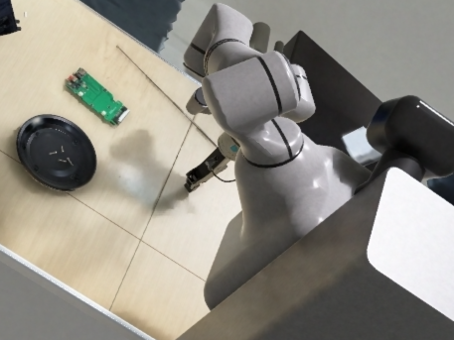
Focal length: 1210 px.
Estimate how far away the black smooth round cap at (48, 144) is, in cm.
204.9
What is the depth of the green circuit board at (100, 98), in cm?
216.7
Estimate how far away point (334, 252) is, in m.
1.384
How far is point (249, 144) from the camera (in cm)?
154.5
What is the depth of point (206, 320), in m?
1.663
